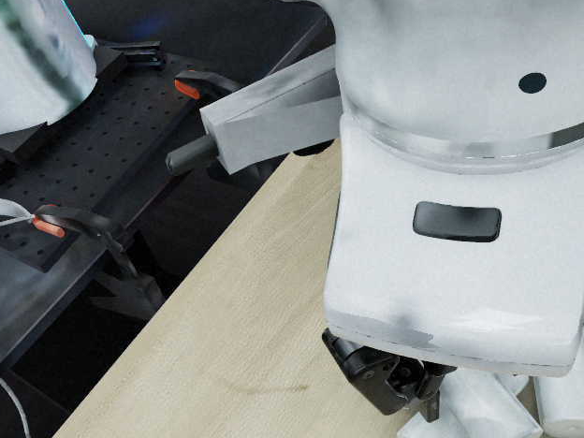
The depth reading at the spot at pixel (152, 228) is 67.8 inches.
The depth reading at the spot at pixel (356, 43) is 6.7 inches.
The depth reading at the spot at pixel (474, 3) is 5.3 inches.
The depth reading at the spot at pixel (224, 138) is 10.0 inches.
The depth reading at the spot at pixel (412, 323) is 6.2 inches.
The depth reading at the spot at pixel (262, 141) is 10.0 inches.
